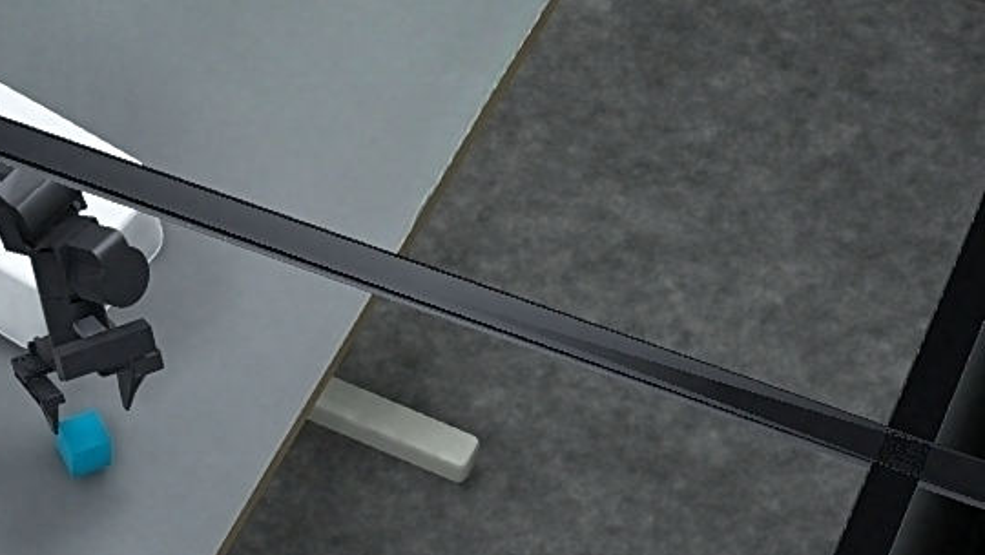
<question>Determine the physical width of the blue cube. Measure in centimeters. Format: JSON</question>
<answer>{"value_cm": 5}</answer>
<question>Along the viewing direction, how far away is the blue cube in centimeters? Format: JSON</question>
<answer>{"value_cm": 432}</answer>
